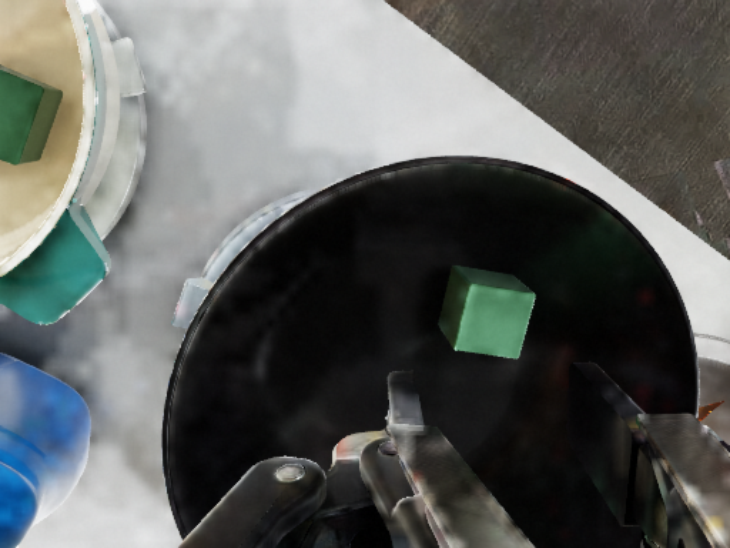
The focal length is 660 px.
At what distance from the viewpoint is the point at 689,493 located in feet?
0.297

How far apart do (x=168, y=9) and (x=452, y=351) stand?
170 millimetres

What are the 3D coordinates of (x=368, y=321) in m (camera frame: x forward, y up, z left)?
(0.255, -0.018, -0.001)

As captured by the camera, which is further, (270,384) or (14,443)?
(270,384)

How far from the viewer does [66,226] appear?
180 millimetres

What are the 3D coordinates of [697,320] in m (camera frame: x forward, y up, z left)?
(0.319, -0.022, -0.160)

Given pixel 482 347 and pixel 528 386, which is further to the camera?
pixel 528 386

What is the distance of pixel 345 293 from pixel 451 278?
0.040m

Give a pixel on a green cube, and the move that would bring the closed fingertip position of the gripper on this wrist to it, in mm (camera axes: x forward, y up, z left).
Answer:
[478,294], offset (62, 25, -8)

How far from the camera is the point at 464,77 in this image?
0.274m

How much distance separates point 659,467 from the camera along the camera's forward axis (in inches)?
4.48

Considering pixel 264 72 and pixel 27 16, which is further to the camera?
pixel 264 72

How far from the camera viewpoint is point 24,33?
8.53 inches

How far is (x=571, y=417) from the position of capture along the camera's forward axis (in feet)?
0.543

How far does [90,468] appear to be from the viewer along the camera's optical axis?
28.2 cm

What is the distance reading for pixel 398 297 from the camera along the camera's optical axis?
255 millimetres

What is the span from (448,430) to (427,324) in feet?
0.153

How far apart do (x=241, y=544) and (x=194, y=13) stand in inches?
8.35
